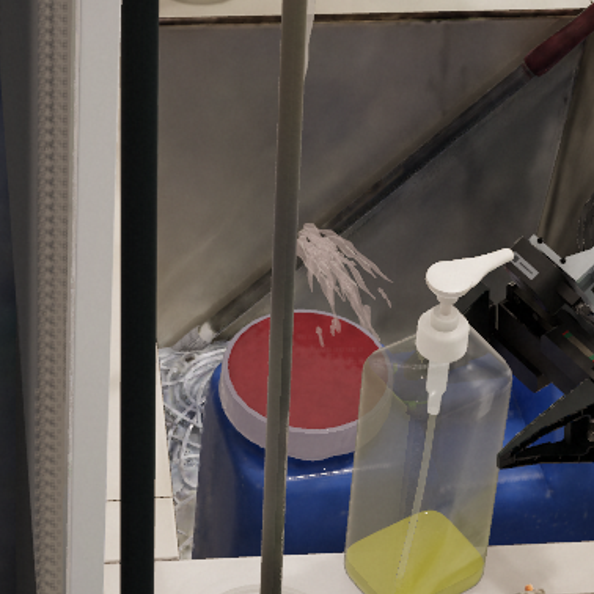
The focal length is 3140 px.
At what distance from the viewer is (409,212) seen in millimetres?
2816

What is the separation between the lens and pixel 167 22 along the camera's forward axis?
264.8 cm

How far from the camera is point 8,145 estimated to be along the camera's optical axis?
244.3 centimetres

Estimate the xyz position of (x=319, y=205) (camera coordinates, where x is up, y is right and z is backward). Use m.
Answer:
(0.082, 0.020, -2.797)

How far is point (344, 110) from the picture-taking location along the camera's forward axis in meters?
2.73

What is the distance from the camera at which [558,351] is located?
2118 mm

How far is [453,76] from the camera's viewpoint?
8.923 ft

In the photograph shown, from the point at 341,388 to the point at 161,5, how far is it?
0.49 m

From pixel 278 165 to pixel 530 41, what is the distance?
3.227 feet

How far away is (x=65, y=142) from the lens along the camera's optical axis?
161.2 centimetres

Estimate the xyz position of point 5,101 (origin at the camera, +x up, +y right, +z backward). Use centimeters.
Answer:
(15.3, -22.8, -247.8)

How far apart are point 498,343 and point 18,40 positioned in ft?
1.29

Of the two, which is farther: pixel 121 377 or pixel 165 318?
pixel 165 318

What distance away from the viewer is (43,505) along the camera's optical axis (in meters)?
2.04

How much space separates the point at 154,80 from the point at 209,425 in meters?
0.71

